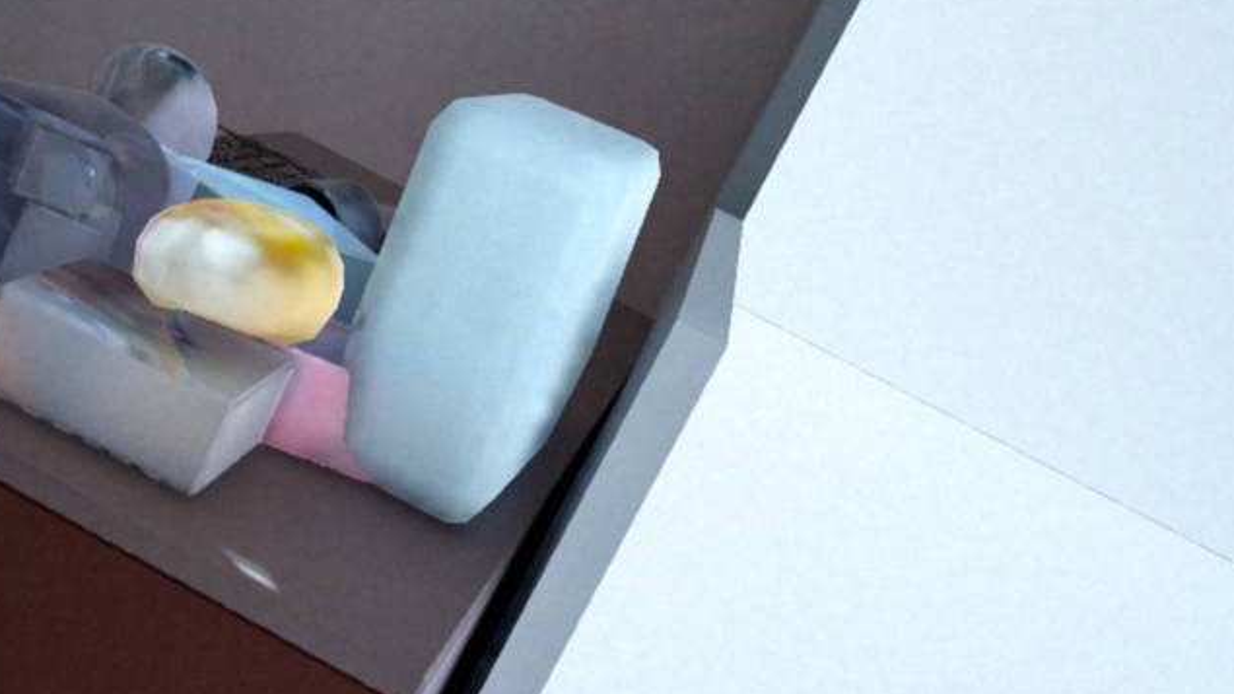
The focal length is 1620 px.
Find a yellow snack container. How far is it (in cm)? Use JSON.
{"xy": [224, 275], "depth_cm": 70.8}
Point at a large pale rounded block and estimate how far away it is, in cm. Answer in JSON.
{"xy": [438, 374], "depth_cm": 84.0}
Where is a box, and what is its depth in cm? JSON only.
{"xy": [133, 378], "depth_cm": 74.2}
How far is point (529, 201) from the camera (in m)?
0.816
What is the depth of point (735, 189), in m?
1.582
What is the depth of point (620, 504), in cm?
87.6
